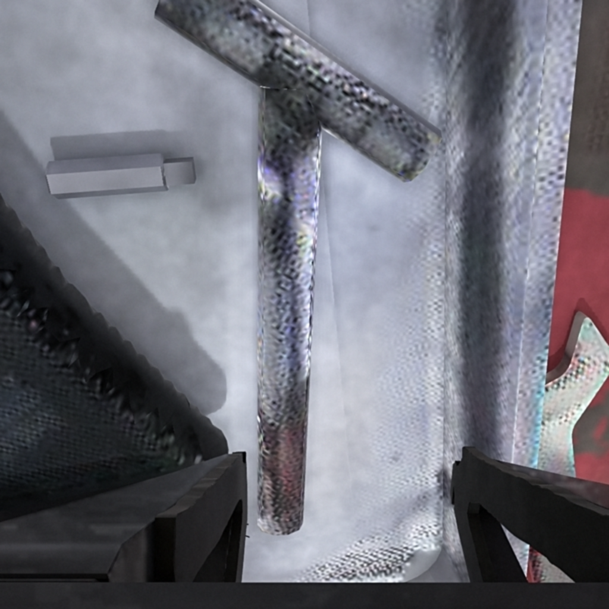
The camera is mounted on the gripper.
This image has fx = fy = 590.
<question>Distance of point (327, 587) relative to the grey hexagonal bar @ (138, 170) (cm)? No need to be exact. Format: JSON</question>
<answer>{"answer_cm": 14}</answer>
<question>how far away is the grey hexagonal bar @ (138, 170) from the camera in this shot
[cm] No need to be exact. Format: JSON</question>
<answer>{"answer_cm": 16}</answer>
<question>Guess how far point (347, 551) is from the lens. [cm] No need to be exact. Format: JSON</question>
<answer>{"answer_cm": 25}</answer>
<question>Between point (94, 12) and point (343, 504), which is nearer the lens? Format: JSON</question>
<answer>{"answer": "point (94, 12)"}</answer>
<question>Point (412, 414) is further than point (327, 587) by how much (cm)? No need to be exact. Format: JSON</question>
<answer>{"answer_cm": 17}</answer>
